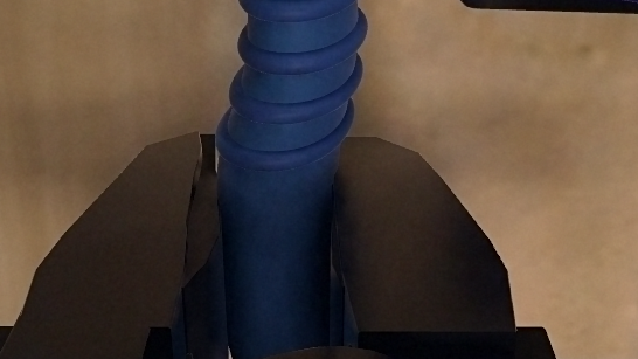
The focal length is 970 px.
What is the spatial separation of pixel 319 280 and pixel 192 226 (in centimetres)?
1.9

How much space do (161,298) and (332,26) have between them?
0.032 metres

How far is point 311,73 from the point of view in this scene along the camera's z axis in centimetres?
9.8

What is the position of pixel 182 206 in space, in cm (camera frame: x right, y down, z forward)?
(-1.5, 0.3, 10.4)

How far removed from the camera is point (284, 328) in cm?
11.3

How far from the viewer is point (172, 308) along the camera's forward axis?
0.087m

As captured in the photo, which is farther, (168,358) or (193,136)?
(193,136)

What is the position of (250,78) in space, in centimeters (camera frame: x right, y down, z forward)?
(-0.7, -1.0, 10.1)

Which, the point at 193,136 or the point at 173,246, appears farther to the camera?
the point at 193,136

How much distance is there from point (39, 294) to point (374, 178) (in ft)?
0.133

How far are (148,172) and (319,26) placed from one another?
29mm

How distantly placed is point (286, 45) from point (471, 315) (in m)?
0.032

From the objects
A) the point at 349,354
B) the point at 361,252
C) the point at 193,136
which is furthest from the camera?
the point at 193,136

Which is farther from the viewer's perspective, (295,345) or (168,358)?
(295,345)

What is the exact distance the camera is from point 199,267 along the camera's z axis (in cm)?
9.5

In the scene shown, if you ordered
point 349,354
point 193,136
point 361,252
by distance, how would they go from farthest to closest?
1. point 193,136
2. point 361,252
3. point 349,354

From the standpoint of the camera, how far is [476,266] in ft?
0.303

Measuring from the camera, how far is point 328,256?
0.385 ft

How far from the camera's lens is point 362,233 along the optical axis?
0.324 feet

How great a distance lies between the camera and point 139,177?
11.1 cm

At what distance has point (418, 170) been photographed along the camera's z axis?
114mm

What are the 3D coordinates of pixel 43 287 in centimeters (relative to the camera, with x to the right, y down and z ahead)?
(-2.6, 1.0, 9.0)
